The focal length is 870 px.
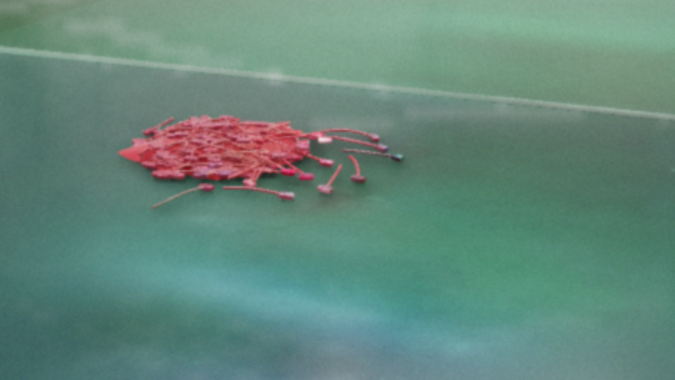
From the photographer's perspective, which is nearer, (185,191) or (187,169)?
(185,191)

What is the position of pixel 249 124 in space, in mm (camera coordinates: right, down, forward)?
(-43, -32, 424)

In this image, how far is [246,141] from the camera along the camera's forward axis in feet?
1.301

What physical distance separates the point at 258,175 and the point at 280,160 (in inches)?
0.78

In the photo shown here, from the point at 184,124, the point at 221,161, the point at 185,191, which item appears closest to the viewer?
the point at 185,191

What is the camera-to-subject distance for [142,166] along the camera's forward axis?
15.21 inches

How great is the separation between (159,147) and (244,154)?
4.0 cm

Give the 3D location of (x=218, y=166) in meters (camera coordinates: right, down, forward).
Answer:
(-0.052, -0.010, 0.380)

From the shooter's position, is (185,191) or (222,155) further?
(222,155)

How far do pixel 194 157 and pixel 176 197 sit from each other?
0.033 m

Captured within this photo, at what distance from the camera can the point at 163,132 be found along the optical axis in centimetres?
41.8

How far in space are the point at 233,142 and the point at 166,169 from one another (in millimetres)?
33

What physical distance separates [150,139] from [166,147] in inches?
0.87

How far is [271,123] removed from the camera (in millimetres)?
438

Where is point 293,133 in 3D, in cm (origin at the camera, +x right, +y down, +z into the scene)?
(-2.1, -2.7, 41.6)

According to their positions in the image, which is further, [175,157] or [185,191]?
[175,157]

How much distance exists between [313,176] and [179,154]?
6.5cm

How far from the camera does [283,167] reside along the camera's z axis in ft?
1.231

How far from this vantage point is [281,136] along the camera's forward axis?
419 millimetres

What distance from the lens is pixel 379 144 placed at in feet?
1.349

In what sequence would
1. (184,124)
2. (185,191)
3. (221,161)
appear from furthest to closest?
(184,124) → (221,161) → (185,191)

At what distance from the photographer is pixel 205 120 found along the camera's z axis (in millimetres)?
427

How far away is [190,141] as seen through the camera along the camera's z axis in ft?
1.300
